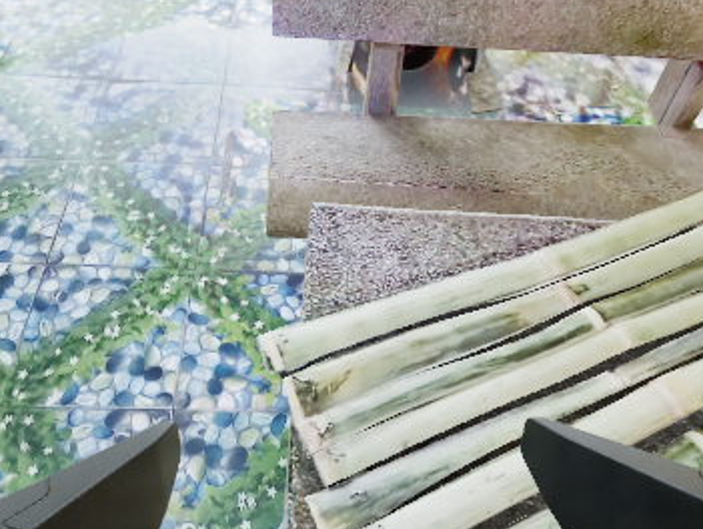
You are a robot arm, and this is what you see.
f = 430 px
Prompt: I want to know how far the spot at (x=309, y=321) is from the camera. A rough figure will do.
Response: 38 cm.

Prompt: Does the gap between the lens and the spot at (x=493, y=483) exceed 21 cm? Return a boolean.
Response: True

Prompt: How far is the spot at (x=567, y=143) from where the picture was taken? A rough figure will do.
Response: 103 cm.

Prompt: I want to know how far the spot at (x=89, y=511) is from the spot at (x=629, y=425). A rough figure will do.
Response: 41 cm.

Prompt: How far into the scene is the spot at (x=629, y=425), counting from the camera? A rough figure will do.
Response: 35 cm.

